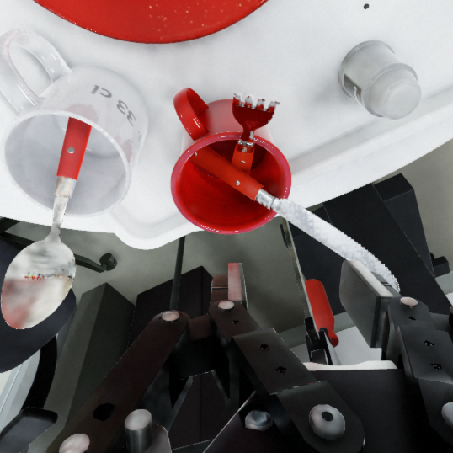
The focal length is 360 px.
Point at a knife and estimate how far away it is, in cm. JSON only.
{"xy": [308, 221], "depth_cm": 27.0}
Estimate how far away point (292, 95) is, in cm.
30.7
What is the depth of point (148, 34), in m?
0.25
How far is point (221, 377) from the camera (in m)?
0.12
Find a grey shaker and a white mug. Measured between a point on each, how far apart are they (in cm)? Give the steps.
Grey shaker: at (389, 83), depth ≈ 23.8 cm
White mug: at (80, 100), depth ≈ 22.8 cm
Gap in the image plane ≈ 20.2 cm
Depth gap = 23.8 - 22.8 = 1.0 cm
Distance = √(gap in the image plane² + depth gap²) = √(20.2² + 1.0²) = 20.2 cm
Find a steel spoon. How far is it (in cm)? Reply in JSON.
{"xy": [44, 285], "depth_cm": 24.0}
